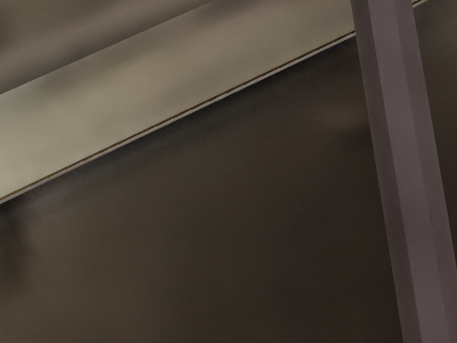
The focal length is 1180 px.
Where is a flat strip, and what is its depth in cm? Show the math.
Location: (141, 79)
Edges: (100, 50), (139, 137)
Size in pixels = sqrt((139 - 100)^2 + (137 - 50)^2) = 95 px
True size: about 1.9 cm
Depth = focal length * true size / size in pixels = 1180 * 1.9 / 95 = 23.6 cm
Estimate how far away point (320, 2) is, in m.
0.237
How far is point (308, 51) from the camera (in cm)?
23.2
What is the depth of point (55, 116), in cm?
21.7
